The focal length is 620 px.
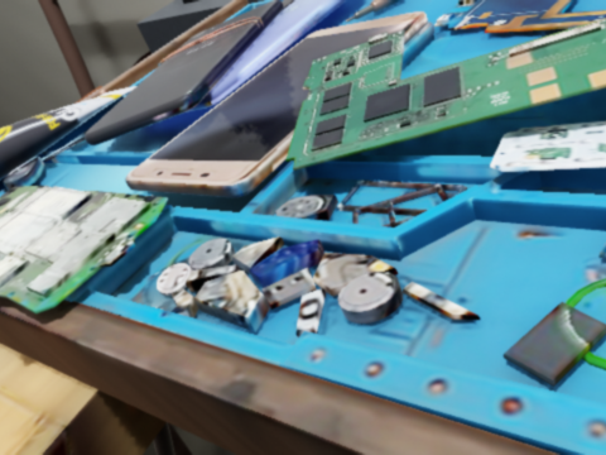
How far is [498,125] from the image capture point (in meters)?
0.221

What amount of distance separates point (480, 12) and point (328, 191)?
148 mm

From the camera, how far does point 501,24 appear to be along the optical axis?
0.285m

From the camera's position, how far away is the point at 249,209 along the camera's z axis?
0.221 m

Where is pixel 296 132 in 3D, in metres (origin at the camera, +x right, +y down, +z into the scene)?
(-0.003, -0.036, 0.237)

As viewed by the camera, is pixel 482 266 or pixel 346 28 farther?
pixel 346 28

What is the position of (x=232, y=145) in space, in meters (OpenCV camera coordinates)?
(-0.029, -0.033, 0.254)

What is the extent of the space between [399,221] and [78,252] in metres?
0.114

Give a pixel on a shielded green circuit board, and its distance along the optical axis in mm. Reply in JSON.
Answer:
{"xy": [20, 238], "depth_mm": 251}

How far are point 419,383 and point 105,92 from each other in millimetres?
354

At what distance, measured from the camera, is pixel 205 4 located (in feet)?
2.053

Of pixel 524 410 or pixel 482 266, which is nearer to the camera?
pixel 524 410

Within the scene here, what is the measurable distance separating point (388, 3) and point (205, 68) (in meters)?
0.123

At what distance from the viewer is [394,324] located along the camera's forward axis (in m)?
0.159

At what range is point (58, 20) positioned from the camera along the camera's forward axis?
1304 millimetres

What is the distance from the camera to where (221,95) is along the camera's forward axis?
1.057ft

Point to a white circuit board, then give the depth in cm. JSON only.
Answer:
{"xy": [581, 140], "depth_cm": 17.9}

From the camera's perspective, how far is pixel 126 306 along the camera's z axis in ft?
0.648

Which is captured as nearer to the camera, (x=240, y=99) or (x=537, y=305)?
(x=537, y=305)
